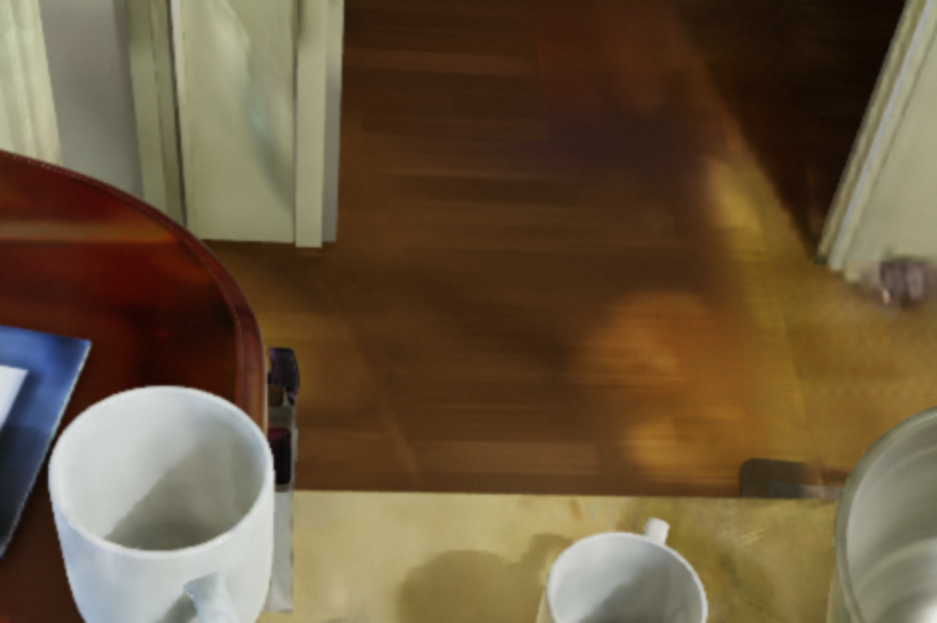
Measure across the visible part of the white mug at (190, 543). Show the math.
True size ≈ 7.9 cm
Edge pixels: (60, 543), (273, 543)
Size in pixels = 273 - 60 = 213 px
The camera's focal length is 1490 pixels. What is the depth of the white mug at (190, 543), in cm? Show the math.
Depth = focal length * true size / size in pixels = 1490 * 7.9 / 213 = 55.3 cm
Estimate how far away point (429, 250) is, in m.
2.365
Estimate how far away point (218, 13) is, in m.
1.998
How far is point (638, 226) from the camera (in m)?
2.468
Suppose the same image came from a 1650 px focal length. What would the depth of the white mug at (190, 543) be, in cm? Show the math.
Depth = focal length * true size / size in pixels = 1650 * 7.9 / 213 = 61.2 cm
